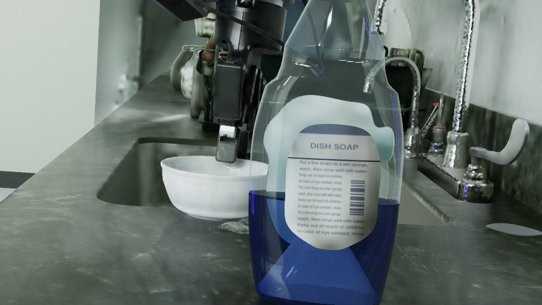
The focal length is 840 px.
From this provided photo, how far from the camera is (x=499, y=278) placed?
0.71 metres

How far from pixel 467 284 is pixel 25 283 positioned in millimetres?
345

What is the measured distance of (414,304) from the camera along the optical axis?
619 millimetres

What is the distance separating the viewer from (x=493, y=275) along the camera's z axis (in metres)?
0.71

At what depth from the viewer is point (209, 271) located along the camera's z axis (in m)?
0.66

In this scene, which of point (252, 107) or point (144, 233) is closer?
point (144, 233)

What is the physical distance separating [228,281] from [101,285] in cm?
9.7

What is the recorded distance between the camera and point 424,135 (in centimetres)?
138.0

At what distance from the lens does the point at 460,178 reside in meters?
1.06

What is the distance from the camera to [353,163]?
571mm

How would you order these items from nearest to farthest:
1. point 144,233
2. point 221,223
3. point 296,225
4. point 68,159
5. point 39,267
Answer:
point 296,225, point 39,267, point 144,233, point 221,223, point 68,159

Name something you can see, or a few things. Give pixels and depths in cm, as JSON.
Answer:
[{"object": "faucet spout", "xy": [469, 43], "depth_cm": 111.7}, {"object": "clear bottle", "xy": [296, 215], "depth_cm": 57.7}, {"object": "faucet handle", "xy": [520, 141], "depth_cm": 95.3}]

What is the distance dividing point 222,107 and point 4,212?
9.28 inches

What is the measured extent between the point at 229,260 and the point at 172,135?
0.74 m

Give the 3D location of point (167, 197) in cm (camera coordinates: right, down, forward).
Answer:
(-17.2, 7.4, 139.6)

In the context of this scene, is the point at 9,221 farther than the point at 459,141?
No

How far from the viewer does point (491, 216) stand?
0.96 metres

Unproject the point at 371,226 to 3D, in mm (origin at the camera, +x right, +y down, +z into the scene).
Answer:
(69, 51, 576)
